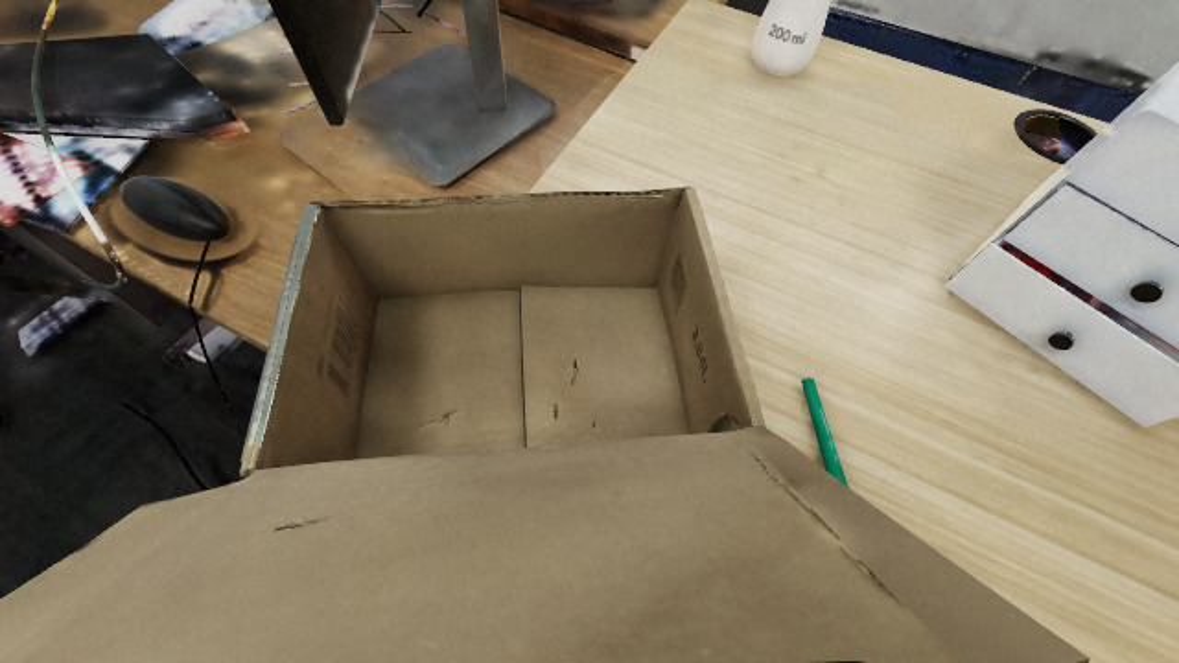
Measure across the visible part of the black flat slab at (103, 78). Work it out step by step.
True size ≈ 18.6 cm
Opposite edges: (40, 75), (204, 84)
Apparent size = √((204 - 40)² + (84 - 75)²) = 164 px
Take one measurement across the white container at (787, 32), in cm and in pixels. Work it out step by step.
True size ≈ 6.6 cm
Opposite edges: (759, 23), (817, 42)
Apparent size = √((817 - 759)² + (42 - 23)²) = 61 px
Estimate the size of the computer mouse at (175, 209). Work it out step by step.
True size ≈ 12.6 cm
Opposite edges: (119, 187), (231, 232)
Apparent size = √((231 - 119)² + (232 - 187)²) = 121 px
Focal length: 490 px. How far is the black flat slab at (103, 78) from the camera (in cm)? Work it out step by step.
Distance = focal length × true size / apparent size = 490 × 18.6 / 164 = 55.6 cm
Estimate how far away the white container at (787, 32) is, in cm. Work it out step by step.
Distance = focal length × true size / apparent size = 490 × 6.6 / 61 = 53.0 cm
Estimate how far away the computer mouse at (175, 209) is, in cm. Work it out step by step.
Distance = focal length × true size / apparent size = 490 × 12.6 / 121 = 51.0 cm
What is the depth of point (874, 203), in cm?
46.1
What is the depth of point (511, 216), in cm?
30.6
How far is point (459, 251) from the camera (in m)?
0.331
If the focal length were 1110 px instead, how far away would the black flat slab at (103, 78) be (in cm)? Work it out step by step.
Distance = focal length × true size / apparent size = 1110 × 18.6 / 164 = 125.9 cm
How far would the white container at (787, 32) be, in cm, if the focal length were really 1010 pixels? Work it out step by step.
Distance = focal length × true size / apparent size = 1010 × 6.6 / 61 = 109.3 cm
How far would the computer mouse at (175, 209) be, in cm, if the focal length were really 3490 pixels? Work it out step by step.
Distance = focal length × true size / apparent size = 3490 × 12.6 / 121 = 363.4 cm
